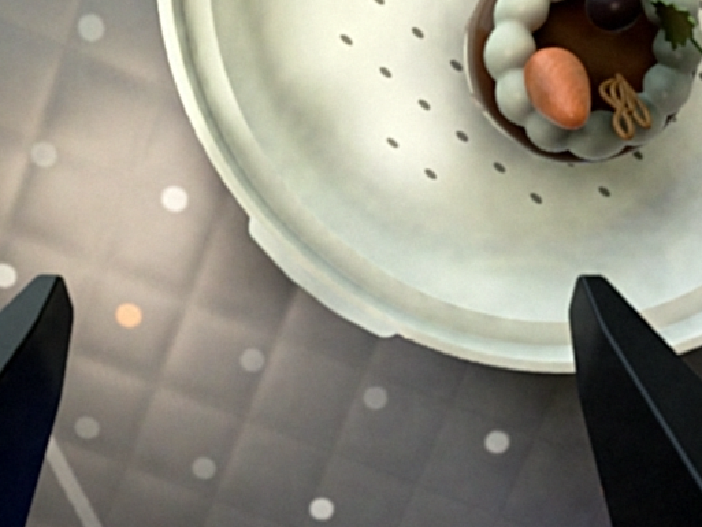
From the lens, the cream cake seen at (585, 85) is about 21 cm away.
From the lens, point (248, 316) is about 30 cm away.
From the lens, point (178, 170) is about 29 cm away.
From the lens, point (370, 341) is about 30 cm away.
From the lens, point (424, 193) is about 29 cm away.
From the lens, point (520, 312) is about 26 cm away.
